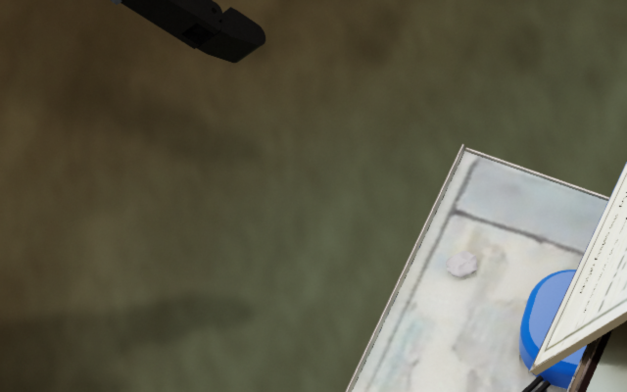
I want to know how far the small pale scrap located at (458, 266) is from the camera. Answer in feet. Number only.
4.6
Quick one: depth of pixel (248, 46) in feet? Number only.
6.9
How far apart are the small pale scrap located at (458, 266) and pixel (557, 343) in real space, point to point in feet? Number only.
2.0
